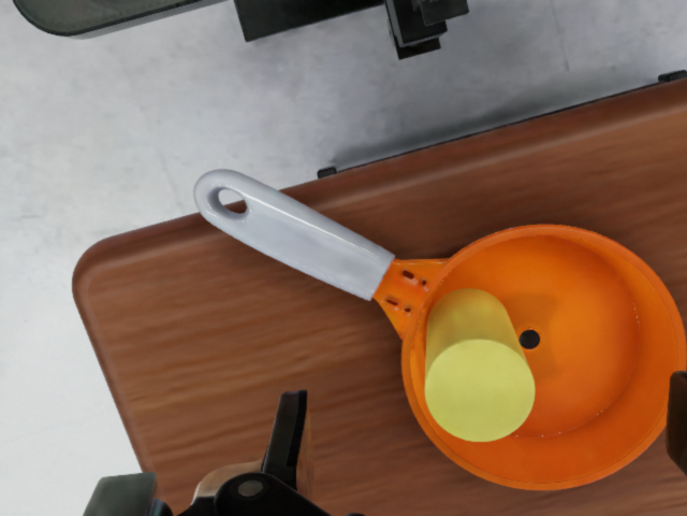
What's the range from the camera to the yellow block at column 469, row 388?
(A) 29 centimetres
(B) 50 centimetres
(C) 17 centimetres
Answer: (C)
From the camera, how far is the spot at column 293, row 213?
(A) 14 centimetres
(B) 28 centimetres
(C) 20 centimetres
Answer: (C)
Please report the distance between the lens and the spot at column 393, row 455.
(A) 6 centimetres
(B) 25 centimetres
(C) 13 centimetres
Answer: (B)
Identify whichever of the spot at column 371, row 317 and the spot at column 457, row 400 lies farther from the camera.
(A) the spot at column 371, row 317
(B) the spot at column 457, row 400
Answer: (A)
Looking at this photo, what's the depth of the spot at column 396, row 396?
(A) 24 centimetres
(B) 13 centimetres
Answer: (A)
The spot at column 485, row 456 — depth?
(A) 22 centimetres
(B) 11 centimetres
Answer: (A)
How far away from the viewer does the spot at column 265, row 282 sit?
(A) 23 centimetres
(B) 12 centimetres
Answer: (A)
